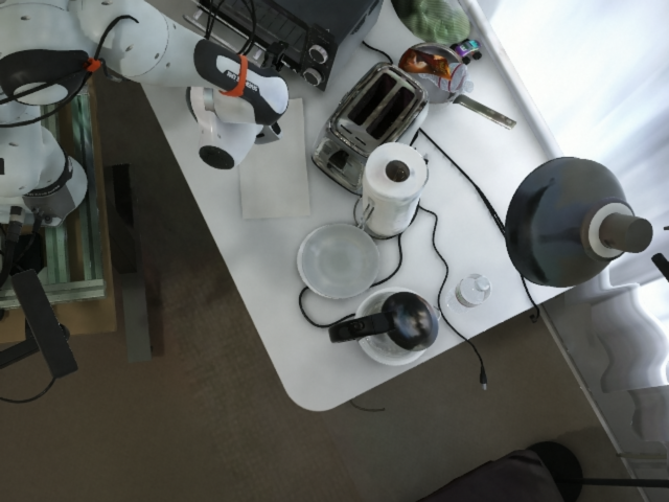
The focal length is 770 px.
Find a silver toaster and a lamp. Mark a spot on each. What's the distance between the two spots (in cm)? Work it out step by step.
Silver toaster: at (370, 119), depth ≈ 159.9 cm
Lamp: at (556, 229), depth ≈ 111.9 cm
Difference across the image ≈ 34.7 cm
Depth difference = 159.9 - 111.9 = 48.0 cm
Distance = √(difference across the image² + depth difference²) = √(34.7² + 48.0²) = 59.2 cm
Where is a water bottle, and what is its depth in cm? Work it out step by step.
Position in the image: (467, 300)
Opposite edges: (460, 281), (477, 306)
Size in pixels = √((477 - 460)² + (306 - 281)²) = 30 px
Actual size ≈ 6.5 cm
Depth = focal length × actual size / size in pixels = 770 × 6.5 / 30 = 166.8 cm
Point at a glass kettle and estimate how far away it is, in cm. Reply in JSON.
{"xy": [383, 332], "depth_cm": 146.3}
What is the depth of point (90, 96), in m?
1.74
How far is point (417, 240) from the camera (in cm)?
173.3
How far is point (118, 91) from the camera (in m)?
2.54
